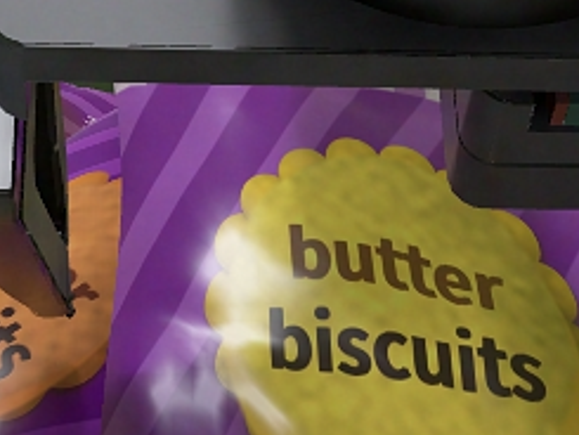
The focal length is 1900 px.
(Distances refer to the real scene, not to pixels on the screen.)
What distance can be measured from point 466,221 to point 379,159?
0.063 ft

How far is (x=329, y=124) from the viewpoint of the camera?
1.045 ft

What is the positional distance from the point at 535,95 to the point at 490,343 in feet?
0.271

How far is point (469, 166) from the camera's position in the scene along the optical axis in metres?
0.207

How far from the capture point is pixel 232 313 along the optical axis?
283 millimetres

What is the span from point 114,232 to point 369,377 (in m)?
0.068

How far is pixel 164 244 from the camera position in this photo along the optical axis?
299mm

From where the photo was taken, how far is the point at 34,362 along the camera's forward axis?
0.298 meters

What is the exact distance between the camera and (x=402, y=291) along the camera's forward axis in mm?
284

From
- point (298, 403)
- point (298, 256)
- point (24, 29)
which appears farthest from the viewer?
point (298, 256)

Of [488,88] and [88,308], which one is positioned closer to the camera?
[488,88]

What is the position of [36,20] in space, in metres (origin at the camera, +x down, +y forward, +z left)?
(-0.019, 0.188, 0.025)

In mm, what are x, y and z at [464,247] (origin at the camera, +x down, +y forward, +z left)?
(5, 296, -27)

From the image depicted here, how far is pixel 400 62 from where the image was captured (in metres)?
0.190

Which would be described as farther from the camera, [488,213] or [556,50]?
[488,213]

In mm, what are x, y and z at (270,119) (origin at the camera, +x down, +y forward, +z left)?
(-17, 321, 3)

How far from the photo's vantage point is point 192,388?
0.273 meters

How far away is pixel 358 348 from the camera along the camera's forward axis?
0.276m

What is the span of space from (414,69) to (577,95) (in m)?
0.019

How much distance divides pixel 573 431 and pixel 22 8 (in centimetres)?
11.6

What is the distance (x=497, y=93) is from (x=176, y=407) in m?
0.093

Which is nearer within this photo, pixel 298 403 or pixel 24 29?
pixel 24 29

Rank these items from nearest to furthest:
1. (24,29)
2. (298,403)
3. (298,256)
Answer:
1. (24,29)
2. (298,403)
3. (298,256)
